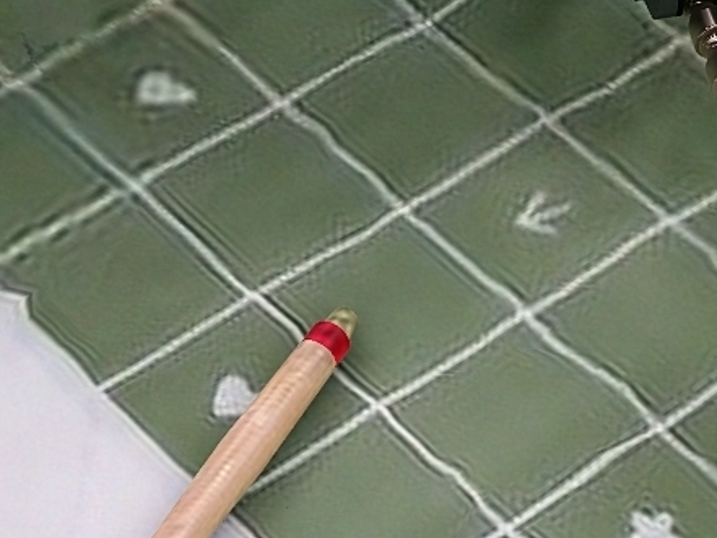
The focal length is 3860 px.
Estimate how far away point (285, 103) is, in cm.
101.5
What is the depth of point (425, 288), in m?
0.972
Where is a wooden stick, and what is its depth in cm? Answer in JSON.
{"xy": [259, 439], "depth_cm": 92.3}
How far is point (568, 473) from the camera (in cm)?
93.3
